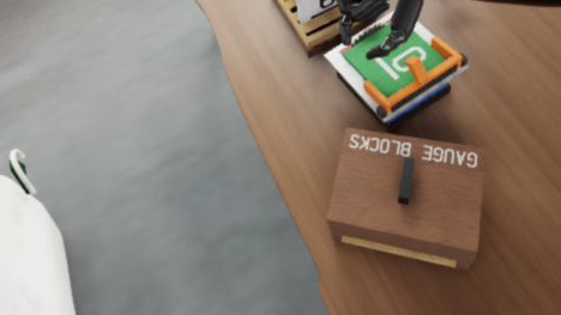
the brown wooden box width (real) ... 183 mm
